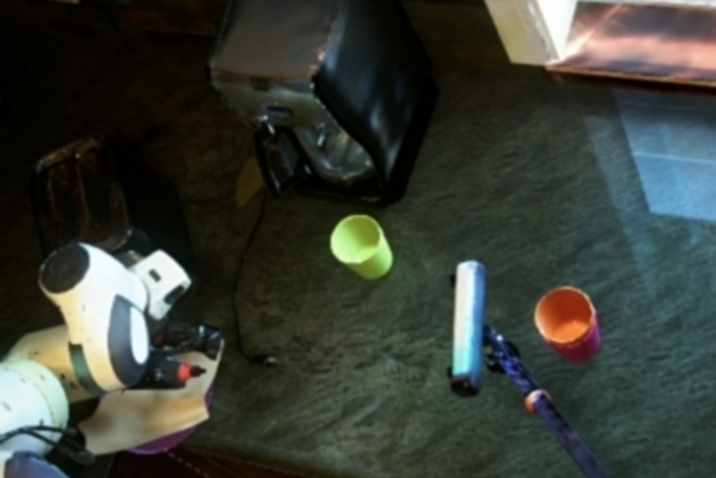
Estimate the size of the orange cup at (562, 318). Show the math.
Real span ≈ 7.8 cm
Edge pixels: (544, 337), (585, 297)
Span in the image = √((585 − 544)² + (337 − 297)²) = 57 px
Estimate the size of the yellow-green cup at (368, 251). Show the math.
Real span ≈ 9.6 cm
Edge pixels: (340, 223), (387, 270)
Span in the image = √((387 − 340)² + (270 − 223)²) = 66 px
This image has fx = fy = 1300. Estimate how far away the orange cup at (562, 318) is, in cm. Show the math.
Distance = focal length × real span ÷ span in the image = 1300 × 7.8 ÷ 57 = 177.9 cm
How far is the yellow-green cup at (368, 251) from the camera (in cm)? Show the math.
Distance = focal length × real span ÷ span in the image = 1300 × 9.6 ÷ 66 = 189.1 cm
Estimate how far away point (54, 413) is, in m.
1.321
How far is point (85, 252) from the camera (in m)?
1.548
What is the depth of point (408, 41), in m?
1.883
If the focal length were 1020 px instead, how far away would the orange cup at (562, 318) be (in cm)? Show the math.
Distance = focal length × real span ÷ span in the image = 1020 × 7.8 ÷ 57 = 139.6 cm
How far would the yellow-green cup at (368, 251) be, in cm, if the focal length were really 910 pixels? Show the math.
Distance = focal length × real span ÷ span in the image = 910 × 9.6 ÷ 66 = 132.4 cm
